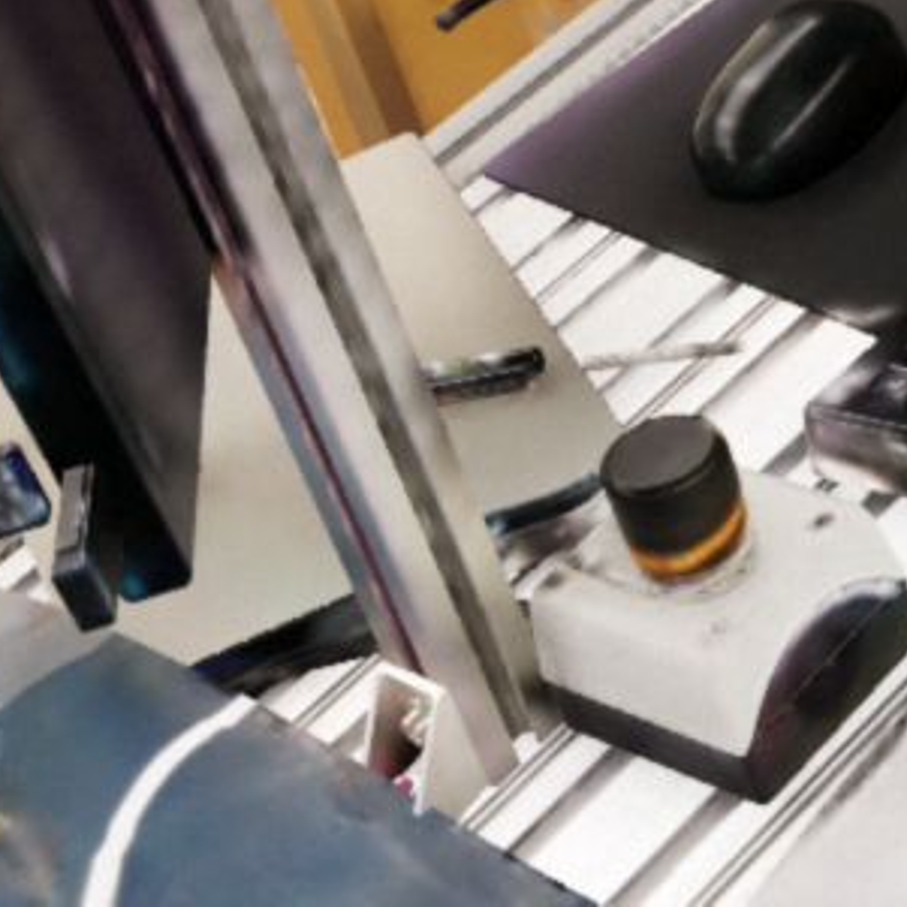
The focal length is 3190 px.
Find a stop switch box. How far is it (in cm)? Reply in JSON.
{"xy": [781, 625], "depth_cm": 84.2}
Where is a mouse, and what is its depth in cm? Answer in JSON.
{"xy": [812, 103], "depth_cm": 107.9}
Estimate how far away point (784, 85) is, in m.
1.08
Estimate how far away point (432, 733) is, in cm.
86.3
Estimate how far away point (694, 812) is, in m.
0.86
